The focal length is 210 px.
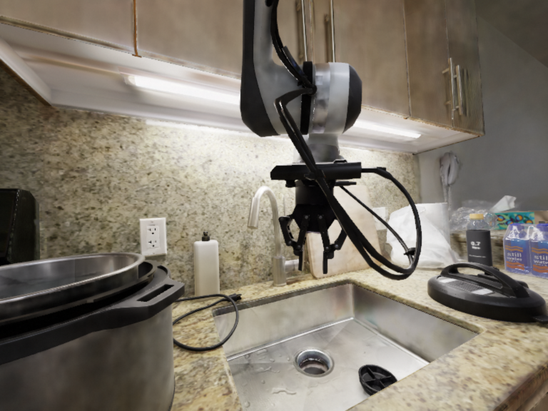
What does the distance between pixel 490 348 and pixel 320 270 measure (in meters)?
0.48

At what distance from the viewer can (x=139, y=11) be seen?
1.292 ft

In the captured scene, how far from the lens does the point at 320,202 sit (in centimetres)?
36.0

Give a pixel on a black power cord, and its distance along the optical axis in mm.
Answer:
(235, 297), 615 mm

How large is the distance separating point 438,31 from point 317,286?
1.11 metres

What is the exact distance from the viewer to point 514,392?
0.29 m

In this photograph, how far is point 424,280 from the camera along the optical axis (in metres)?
0.74

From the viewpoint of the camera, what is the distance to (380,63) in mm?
672

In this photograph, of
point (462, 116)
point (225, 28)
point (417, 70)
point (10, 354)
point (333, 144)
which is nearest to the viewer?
point (10, 354)

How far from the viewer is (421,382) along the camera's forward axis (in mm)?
310

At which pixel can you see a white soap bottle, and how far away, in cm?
(207, 273), 64.0 cm

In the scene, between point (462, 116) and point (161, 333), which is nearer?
point (161, 333)

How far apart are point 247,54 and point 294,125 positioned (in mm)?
149

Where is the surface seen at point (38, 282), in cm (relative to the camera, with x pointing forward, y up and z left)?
(27.7, -10.3, 31.7)

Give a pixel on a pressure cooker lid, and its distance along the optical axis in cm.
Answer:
(516, 302), 45.8 cm

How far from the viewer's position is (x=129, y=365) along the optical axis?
0.18 metres

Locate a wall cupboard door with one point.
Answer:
(421,51)

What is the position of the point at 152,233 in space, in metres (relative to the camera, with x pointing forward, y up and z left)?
(0.636, -0.087, 0.377)

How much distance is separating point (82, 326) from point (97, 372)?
0.04 m

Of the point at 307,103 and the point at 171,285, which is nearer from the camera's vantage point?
the point at 171,285

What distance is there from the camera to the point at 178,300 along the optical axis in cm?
55.7
